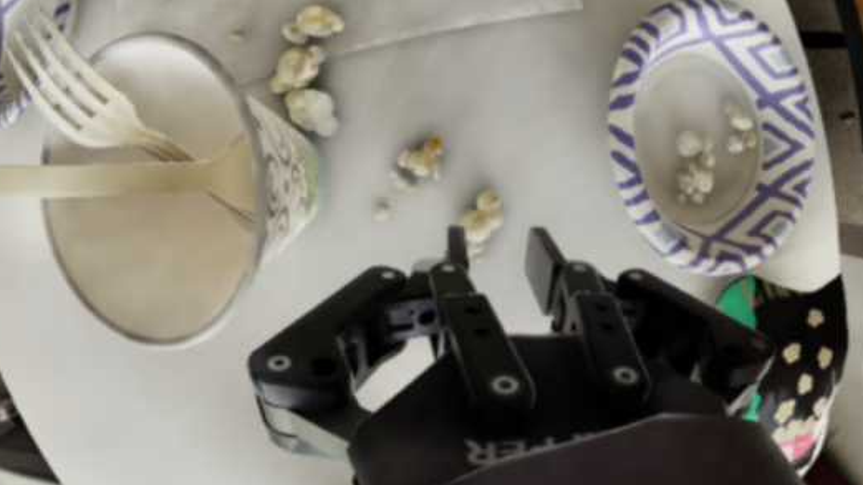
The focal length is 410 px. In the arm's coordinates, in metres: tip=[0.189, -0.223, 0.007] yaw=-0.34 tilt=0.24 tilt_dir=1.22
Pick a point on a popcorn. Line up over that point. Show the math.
Popcorn: pixel (481, 229)
Spot straight below the gripper: (484, 235)
Error right in the image: about -0.004 m
Error up in the image: about 0.006 m
Image right, in the arm's axes = (cos(yaw), sin(yaw)) = (cos(-0.34), sin(-0.34)) = (0.943, -0.333)
Image up, in the arm's axes = (-sin(yaw), cos(yaw)) = (0.333, 0.943)
Move = error right * image right + error up * image up = -0.004 * (0.943, -0.333) + 0.006 * (0.333, 0.943) = (-0.002, 0.007) m
Goal = tip + move = (0.189, -0.223) + (-0.002, 0.007) = (0.187, -0.216) m
Distance to move = sqrt((-0.002)^2 + 0.007^2) = 0.007 m
Lined up before moving (within 0.02 m)? 0.007 < 0.02, so yes
